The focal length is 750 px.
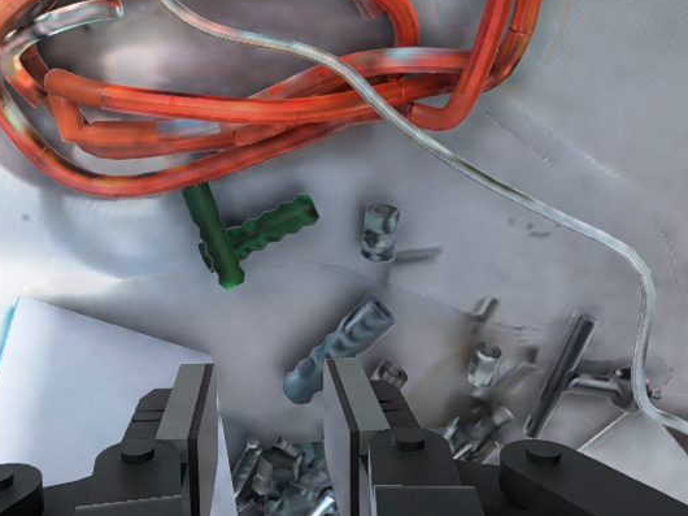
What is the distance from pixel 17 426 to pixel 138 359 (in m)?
0.05

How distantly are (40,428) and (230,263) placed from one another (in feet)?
0.20

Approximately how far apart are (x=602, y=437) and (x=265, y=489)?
5.05 inches

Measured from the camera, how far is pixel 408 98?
0.639 ft

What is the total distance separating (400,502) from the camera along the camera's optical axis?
0.09 m

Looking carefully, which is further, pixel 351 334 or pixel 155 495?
pixel 351 334

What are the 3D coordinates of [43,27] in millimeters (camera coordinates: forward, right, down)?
(168, -70, -53)

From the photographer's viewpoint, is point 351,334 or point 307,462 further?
point 307,462

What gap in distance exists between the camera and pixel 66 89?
0.17m

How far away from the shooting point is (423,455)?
0.11 metres

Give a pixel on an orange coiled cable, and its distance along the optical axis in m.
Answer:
[207, 128], 0.188 m

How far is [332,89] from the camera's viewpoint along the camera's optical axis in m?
0.20

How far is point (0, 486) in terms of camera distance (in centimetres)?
9.9

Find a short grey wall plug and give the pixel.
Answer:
[373, 248]

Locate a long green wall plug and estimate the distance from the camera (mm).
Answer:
[299, 212], 209 mm

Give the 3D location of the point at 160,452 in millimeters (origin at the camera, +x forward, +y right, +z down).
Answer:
(110, -27, 28)

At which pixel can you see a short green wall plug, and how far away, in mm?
[230,267], 203 mm

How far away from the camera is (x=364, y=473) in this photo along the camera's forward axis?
0.12m

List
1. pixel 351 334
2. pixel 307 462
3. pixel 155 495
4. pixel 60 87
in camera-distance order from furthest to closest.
pixel 307 462
pixel 351 334
pixel 60 87
pixel 155 495

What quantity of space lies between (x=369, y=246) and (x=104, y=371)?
0.08 m

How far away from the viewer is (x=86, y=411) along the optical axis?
0.619 ft
